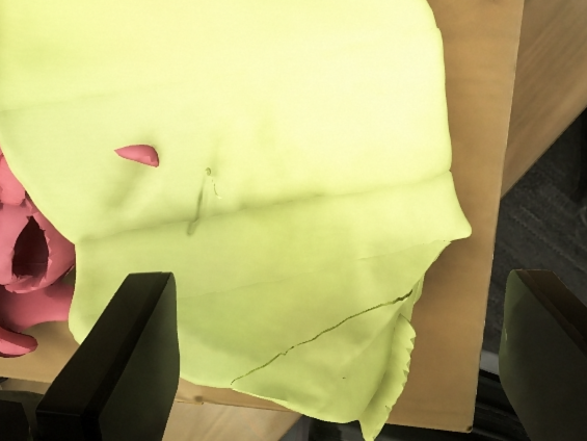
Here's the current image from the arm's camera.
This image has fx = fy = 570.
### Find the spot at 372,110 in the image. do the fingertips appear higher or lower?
lower

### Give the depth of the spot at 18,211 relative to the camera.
roughly 25.7 centimeters

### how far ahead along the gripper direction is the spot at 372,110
roughly 10.9 centimeters

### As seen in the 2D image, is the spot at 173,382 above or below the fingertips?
below

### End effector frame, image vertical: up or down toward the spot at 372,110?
up

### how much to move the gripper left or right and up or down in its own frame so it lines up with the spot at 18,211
left: 13.8 centimeters; down: 3.4 centimeters

